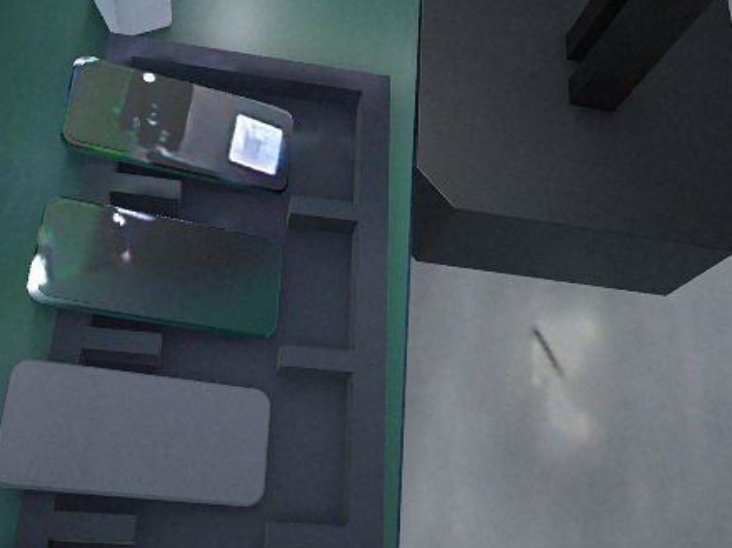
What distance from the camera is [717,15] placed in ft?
4.951

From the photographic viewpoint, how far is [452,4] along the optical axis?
1376mm

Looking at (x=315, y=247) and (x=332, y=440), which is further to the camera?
(x=315, y=247)

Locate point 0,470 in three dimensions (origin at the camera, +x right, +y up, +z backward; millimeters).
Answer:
(-211, -114, -460)

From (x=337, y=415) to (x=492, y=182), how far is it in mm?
772

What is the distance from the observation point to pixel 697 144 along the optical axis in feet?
4.520

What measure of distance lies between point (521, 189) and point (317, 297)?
747 millimetres

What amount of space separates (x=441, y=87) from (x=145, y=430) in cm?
93.5

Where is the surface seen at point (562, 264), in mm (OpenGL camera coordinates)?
(341, 17, -1388)

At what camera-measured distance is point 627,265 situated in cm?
138.1

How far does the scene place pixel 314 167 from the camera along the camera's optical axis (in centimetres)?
62.6

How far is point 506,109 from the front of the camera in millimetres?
1315

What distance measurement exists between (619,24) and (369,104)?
73.0cm

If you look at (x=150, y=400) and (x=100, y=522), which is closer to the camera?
(x=100, y=522)

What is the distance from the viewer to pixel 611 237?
1285mm

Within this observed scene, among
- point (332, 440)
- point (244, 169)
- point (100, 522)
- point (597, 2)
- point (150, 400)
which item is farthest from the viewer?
point (597, 2)

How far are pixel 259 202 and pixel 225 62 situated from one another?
0.373ft

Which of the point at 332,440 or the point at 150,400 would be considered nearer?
the point at 150,400

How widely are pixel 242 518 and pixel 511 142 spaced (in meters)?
0.916

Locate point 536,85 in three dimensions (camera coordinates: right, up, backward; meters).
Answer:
(0.286, 0.317, -1.348)

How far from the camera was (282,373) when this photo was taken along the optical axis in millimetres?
552

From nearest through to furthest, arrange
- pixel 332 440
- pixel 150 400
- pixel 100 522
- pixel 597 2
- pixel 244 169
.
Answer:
1. pixel 100 522
2. pixel 150 400
3. pixel 332 440
4. pixel 244 169
5. pixel 597 2

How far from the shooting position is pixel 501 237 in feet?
4.279
